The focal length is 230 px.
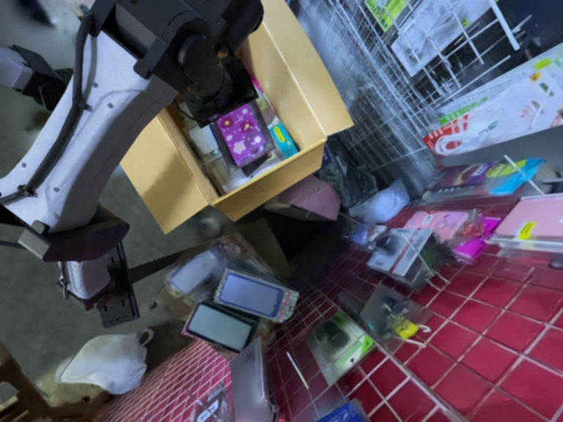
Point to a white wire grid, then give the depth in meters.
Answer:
(487,394), 0.285 meters

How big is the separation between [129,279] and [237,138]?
45.9 centimetres

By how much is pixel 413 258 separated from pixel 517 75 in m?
0.35

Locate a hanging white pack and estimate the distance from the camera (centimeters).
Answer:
(394, 256), 55.2 centimeters

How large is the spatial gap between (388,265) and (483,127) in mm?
324

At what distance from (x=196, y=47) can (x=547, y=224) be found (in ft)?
1.56

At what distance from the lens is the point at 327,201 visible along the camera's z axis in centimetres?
91.8

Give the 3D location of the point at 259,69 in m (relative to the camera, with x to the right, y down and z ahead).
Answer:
(-0.051, -0.322, 0.532)

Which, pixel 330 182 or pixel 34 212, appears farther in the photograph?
pixel 330 182

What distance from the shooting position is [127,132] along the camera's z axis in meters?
0.23

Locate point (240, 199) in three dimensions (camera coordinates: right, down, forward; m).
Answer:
(-0.077, -0.021, 0.438)

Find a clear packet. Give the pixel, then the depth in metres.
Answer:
[394,308], 0.474 metres

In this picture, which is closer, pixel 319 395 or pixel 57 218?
pixel 57 218

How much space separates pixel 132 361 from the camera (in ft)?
3.85

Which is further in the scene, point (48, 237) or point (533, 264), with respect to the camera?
point (533, 264)

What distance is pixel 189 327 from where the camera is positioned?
606 millimetres

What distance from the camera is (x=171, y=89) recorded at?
0.22 metres

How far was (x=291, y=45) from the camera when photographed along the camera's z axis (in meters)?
0.43

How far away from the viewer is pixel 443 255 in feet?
1.69

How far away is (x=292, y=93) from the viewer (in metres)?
0.44

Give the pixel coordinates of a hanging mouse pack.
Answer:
(339,331)
